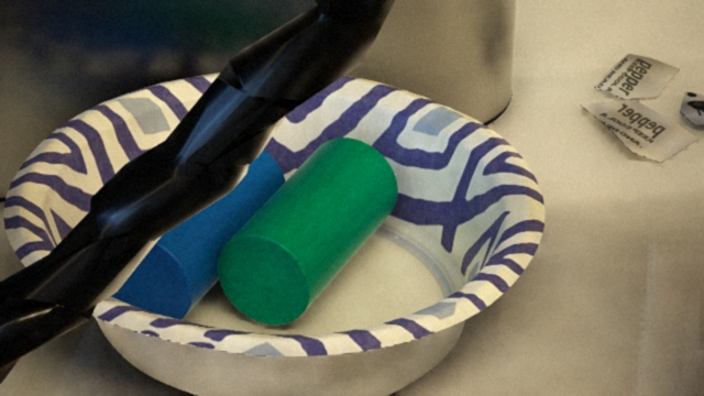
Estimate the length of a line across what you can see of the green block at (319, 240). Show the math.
Physical span: about 2.9 cm
Edge pixels: (272, 195), (345, 265)
Span in the image = sqrt((345 - 272)^2 + (265 - 195)^2) = 101 px
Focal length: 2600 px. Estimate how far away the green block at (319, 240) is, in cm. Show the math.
Depth = focal length * physical span / span in the image = 2600 * 2.9 / 101 = 74.7 cm
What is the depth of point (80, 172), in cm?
75.3
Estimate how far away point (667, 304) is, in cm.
75.1
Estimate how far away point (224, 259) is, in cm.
73.0
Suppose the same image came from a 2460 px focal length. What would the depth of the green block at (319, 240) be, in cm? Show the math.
Depth = focal length * physical span / span in the image = 2460 * 2.9 / 101 = 70.6 cm
